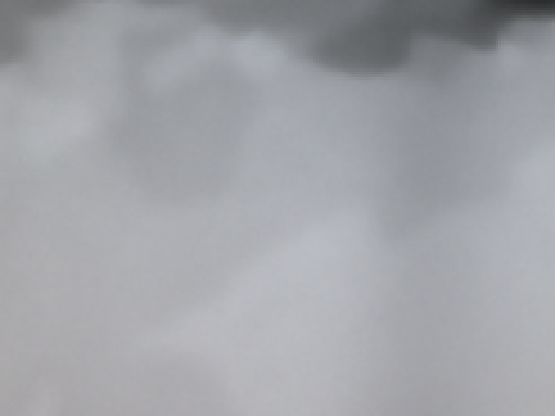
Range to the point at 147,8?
32.9 cm
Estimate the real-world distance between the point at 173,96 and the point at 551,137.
14.2 cm
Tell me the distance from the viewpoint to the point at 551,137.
23.9 cm
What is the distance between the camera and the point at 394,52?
27.2 cm
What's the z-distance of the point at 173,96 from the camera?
30.5 cm
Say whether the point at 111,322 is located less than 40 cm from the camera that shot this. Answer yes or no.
yes
